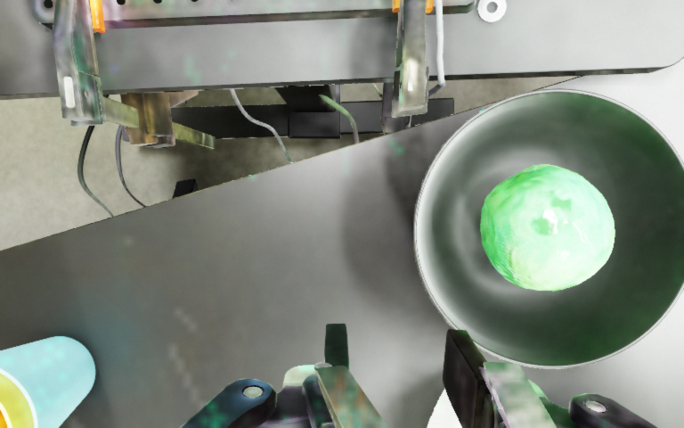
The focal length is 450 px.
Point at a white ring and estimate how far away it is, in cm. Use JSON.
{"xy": [501, 10], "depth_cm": 31.2}
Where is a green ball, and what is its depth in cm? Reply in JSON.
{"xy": [549, 225], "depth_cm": 25.7}
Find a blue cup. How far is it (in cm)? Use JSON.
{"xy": [68, 366], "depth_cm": 32.2}
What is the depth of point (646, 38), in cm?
31.3
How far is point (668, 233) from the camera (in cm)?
29.3
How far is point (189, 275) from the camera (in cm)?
35.2
